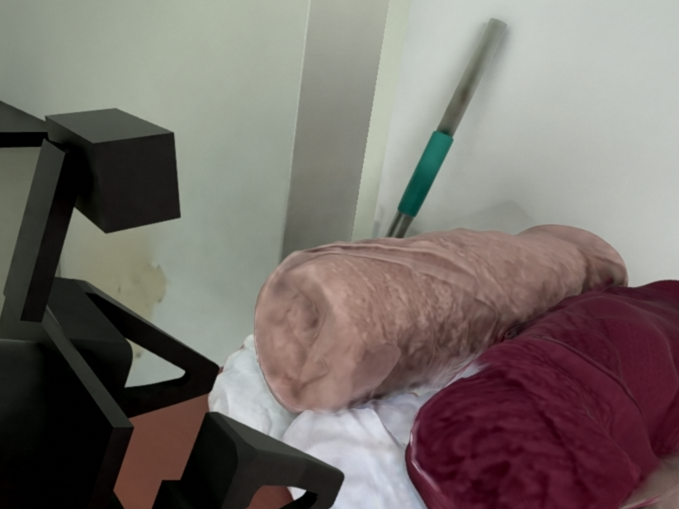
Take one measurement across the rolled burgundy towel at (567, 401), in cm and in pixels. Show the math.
Physical size: about 14.3 cm
Edges: (510, 326), (646, 505)
Size in the image = sqrt((646 - 510)^2 + (505 - 326)^2) = 225 px
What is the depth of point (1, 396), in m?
0.167
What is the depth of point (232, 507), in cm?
16.3
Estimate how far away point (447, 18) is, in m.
0.757
